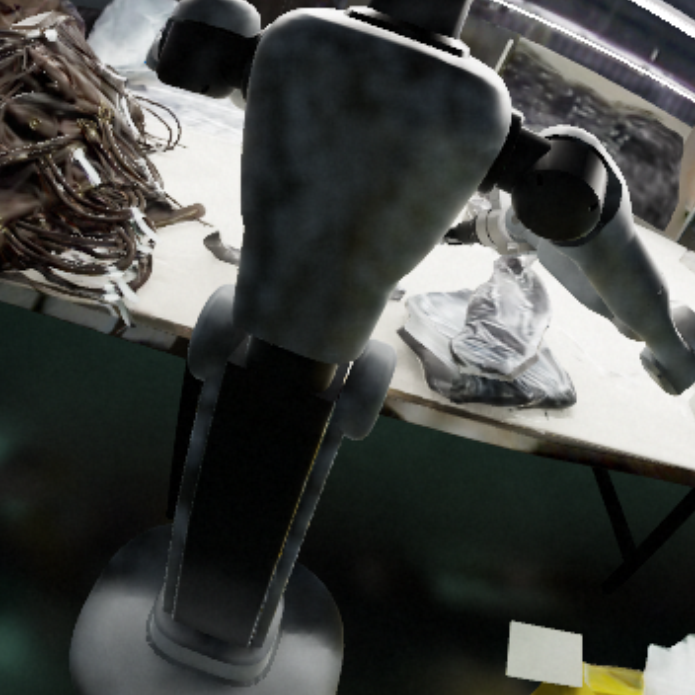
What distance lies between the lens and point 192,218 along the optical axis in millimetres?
1393

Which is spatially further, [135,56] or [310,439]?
[135,56]

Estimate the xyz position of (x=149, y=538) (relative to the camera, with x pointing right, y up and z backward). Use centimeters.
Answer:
(-44.9, -41.0, -125.0)

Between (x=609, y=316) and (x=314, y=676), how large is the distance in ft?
2.90

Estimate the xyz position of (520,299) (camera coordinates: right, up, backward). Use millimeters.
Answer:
(372, 108, -1271)

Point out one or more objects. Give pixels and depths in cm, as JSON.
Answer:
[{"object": "plastic-wrapped package", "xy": [425, 328], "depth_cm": 121.2}]

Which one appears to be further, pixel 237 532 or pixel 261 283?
pixel 237 532

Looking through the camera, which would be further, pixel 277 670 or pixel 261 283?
pixel 277 670

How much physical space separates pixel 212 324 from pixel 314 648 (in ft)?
2.45

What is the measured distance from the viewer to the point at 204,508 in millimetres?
884

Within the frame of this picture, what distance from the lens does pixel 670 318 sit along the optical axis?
27.69 inches

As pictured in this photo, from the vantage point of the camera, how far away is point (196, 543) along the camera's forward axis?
91.9 centimetres

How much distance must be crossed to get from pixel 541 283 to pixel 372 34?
0.93 meters

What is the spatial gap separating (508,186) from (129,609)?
3.408 feet

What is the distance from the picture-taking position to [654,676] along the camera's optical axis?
950mm

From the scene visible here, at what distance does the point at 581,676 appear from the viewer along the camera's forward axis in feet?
3.06

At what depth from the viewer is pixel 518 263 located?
1.34 metres

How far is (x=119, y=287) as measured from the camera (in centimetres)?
107.1
